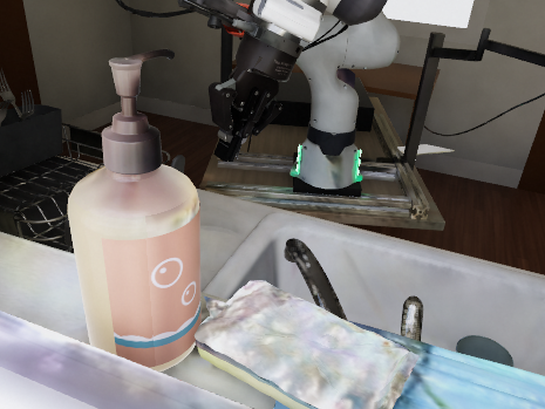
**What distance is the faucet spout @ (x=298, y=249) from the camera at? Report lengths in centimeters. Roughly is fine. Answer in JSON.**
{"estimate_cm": 59}

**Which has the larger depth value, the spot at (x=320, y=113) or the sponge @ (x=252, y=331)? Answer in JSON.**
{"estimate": "spot at (x=320, y=113)"}

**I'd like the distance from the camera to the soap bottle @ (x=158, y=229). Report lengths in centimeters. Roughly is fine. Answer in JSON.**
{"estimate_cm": 23}

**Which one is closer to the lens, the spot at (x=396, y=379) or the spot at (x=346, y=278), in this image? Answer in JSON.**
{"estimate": "spot at (x=396, y=379)"}

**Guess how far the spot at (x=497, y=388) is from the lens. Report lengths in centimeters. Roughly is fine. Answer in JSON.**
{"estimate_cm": 28}

